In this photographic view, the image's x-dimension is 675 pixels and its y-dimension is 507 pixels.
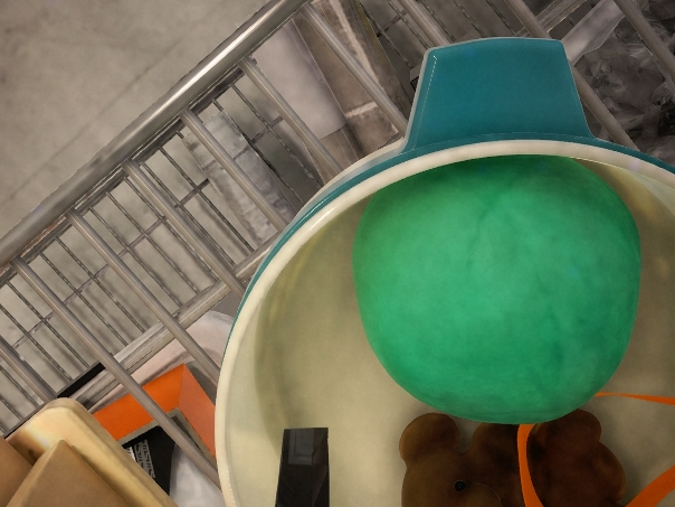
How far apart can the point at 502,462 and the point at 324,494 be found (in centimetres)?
12.6

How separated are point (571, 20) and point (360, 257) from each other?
0.649 meters

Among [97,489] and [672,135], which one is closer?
[97,489]

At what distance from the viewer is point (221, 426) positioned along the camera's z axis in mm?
209

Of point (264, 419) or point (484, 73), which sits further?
point (264, 419)

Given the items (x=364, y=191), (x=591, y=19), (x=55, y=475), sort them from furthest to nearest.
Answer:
(x=591, y=19), (x=55, y=475), (x=364, y=191)

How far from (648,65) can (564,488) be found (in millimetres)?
507

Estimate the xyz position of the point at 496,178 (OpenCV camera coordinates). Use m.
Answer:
(0.032, -0.015, 0.210)

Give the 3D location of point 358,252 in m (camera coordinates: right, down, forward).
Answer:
(0.005, 0.000, 0.229)

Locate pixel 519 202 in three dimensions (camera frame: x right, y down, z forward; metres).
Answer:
(0.036, -0.010, 0.205)

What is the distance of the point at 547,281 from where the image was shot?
0.203 meters

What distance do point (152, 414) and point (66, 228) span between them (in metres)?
0.643

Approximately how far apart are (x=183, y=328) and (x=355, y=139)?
0.559m

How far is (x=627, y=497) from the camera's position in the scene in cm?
27.1

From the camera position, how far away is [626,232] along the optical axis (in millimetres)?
213

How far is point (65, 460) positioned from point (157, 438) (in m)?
0.411

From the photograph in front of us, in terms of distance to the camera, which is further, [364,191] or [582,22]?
[582,22]

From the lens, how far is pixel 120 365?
0.897 ft

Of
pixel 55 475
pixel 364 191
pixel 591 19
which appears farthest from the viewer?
pixel 591 19

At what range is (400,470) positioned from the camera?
0.899 ft

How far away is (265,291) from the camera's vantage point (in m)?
0.203

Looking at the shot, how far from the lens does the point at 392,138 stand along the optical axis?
262 mm

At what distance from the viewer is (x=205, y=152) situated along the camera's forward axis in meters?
0.805
